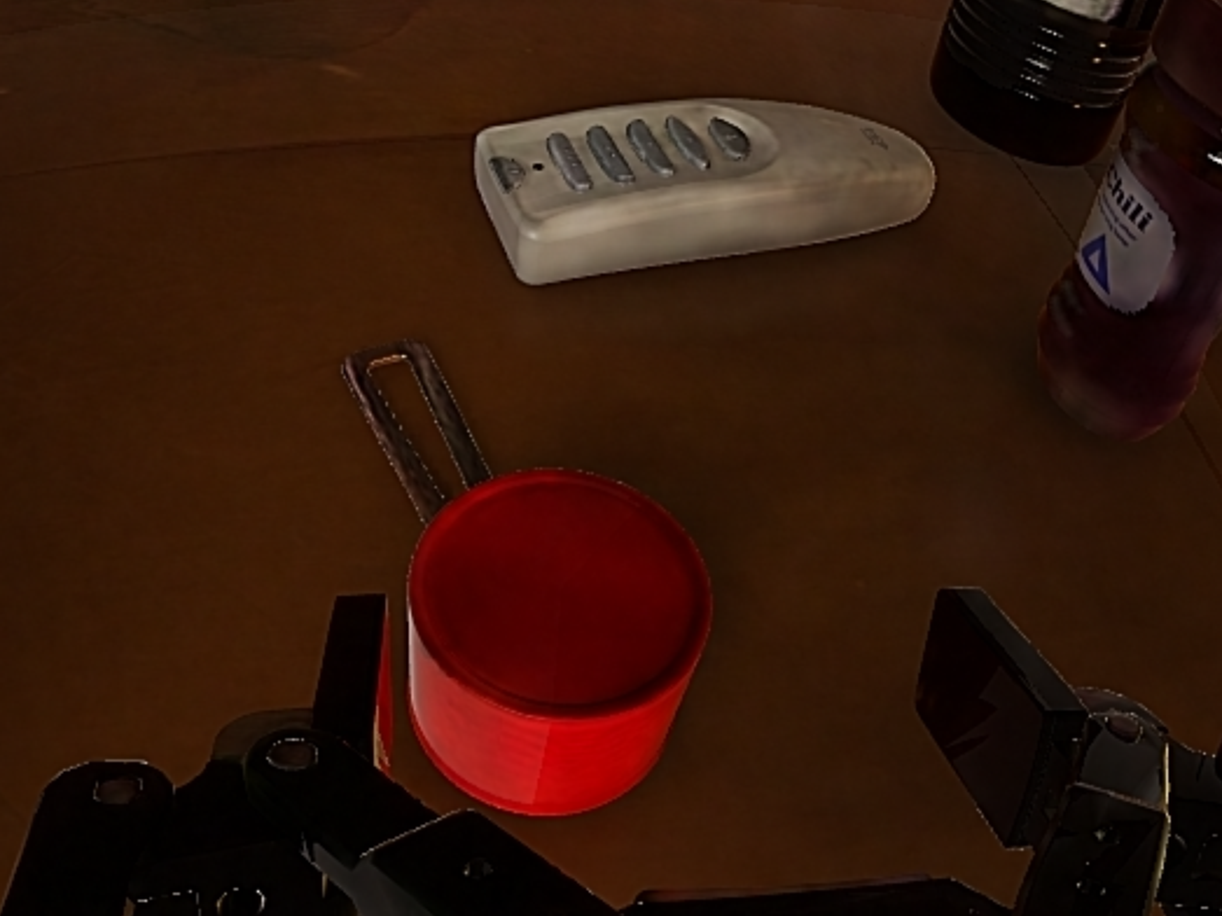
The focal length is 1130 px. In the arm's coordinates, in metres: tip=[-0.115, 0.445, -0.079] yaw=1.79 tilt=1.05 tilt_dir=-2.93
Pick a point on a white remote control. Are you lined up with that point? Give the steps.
White remote control: at (587, 160)
Where the gripper would land if lowered straight down: (647, 639)
Error right in the image ≈ 0.006 m (measured in the arm's xy plane; from this camera angle, the point appears left of the landing spot)
Error up in the image ≈ 0.151 m
Image right, in the arm's axes = (cos(yaw), sin(yaw)) = (cos(1.79), sin(1.79)) = (-0.217, 0.976)
Image up, in the arm's axes = (-sin(yaw), cos(yaw)) = (-0.976, -0.217)
Move = error right × image right + error up × image up = 0.006 × (-0.217, 0.976) + 0.151 × (-0.976, -0.217) = (-0.149, -0.027) m
New position = tip + move = (-0.115, 0.445) + (-0.149, -0.027) = (-0.264, 0.418) m
Length of the move = √((-0.149)² + (-0.027)²) = 0.151 m
Lined up (within 0.02 m)? 0.151 ≥ 0.02, so no
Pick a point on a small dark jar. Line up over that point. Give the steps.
Small dark jar: at (1108, 363)
Where the gripper would land if lowered straight down: (647, 639)
Error right in the image ≈ 0.128 m
Error up in the image ≈ 0.084 m
Image right, in the arm's axes = (cos(yaw), sin(yaw)) = (cos(1.79), sin(1.79)) = (-0.217, 0.976)
Image up, in the arm's axes = (-sin(yaw), cos(yaw)) = (-0.976, -0.217)
Move = error right × image right + error up × image up = 0.128 × (-0.217, 0.976) + 0.084 × (-0.976, -0.217) = (-0.110, 0.107) m
New position = tip + move = (-0.115, 0.445) + (-0.110, 0.107) = (-0.225, 0.552) m
Length of the move = √((-0.110)² + 0.107²) = 0.153 m
Lined up already (within 0.02 m)? 0.153 ≥ 0.02, so no
